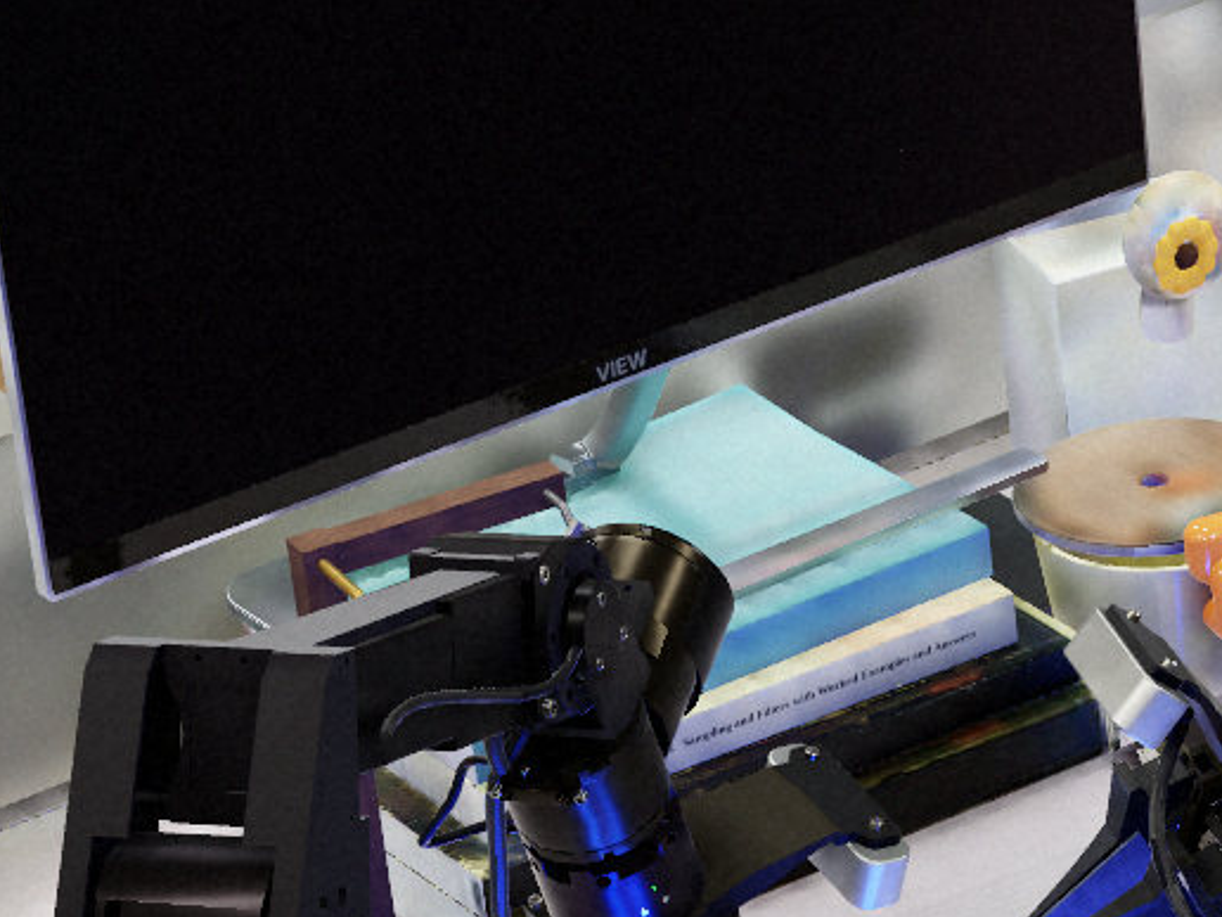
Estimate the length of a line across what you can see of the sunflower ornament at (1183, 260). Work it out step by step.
Physical span ≈ 4.7 cm
Edge pixels: (1122, 229), (1217, 277)
Span in pixels = √((1217 - 1122)² + (277 - 229)²) = 106 px
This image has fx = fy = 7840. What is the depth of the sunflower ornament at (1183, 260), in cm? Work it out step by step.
Distance = focal length · physical span / span in pixels = 7840 · 4.7 / 106 = 347.6 cm
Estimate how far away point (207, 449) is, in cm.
309.1
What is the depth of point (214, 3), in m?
3.017
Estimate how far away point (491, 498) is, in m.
3.043
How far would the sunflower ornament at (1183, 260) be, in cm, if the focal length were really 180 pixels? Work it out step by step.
Distance = focal length · physical span / span in pixels = 180 · 4.7 / 106 = 8.0 cm
